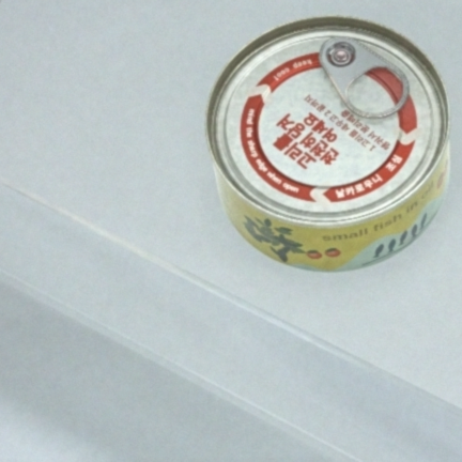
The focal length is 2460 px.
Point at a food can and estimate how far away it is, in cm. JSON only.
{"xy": [334, 149], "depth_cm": 75.3}
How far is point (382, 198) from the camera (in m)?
0.743
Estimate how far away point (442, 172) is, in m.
0.757
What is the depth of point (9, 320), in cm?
76.6
